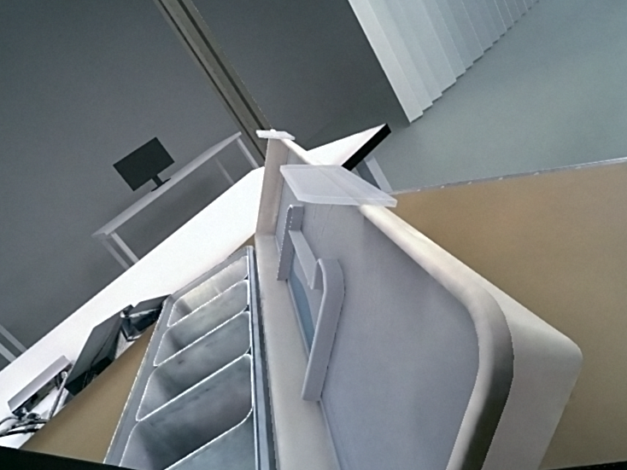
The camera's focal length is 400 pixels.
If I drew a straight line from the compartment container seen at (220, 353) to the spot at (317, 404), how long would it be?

Around 5.7 in, point to point.

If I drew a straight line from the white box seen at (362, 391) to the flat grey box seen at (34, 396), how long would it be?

Around 32.9 in, point to point.

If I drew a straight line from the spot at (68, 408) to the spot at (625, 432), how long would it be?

Around 25.6 in, point to point.

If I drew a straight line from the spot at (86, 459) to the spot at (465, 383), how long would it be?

Around 20.1 in, point to point.

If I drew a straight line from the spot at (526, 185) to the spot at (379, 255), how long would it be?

Around 13.9 in, point to point.

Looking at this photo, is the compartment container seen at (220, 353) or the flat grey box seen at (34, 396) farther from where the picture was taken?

That would be the flat grey box.

